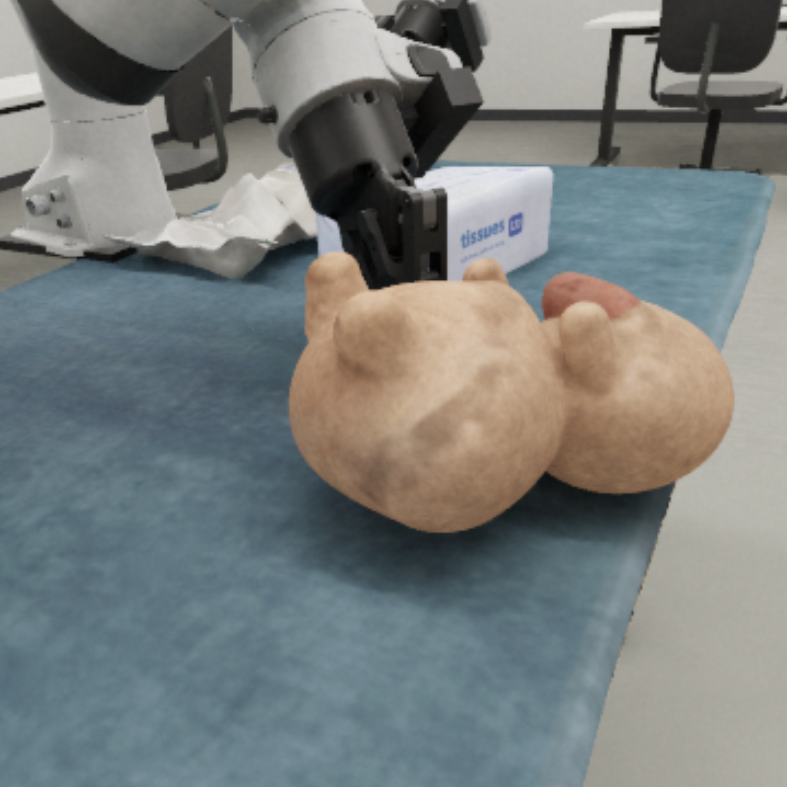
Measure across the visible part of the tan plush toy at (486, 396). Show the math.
Physical size ≈ 22.3 cm
Endpoints: (289, 388), (733, 407)
Apparent size = √((733 − 289)² + (407 − 388)²) = 444 px
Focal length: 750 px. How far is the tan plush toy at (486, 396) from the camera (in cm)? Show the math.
Distance from the camera = focal length × physical size / apparent size = 750 × 22.3 / 444 = 37.7 cm
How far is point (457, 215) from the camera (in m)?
0.659
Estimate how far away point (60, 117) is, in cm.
83.4
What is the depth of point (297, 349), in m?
0.627
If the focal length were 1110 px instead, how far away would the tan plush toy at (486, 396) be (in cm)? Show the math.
Distance from the camera = focal length × physical size / apparent size = 1110 × 22.3 / 444 = 55.8 cm
